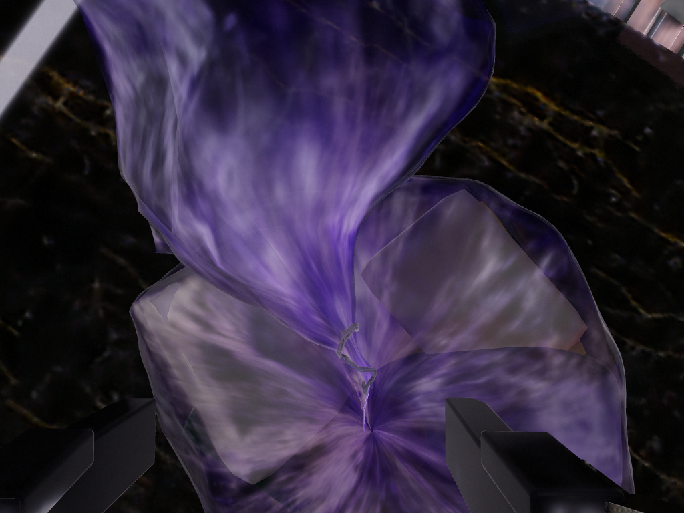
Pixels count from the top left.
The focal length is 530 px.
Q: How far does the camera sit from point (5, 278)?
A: around 0.320 m
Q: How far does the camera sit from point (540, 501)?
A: around 0.071 m
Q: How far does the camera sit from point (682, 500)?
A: around 0.318 m
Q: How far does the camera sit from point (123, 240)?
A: around 0.322 m
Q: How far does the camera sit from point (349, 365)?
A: around 0.206 m
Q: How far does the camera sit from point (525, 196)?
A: around 0.324 m
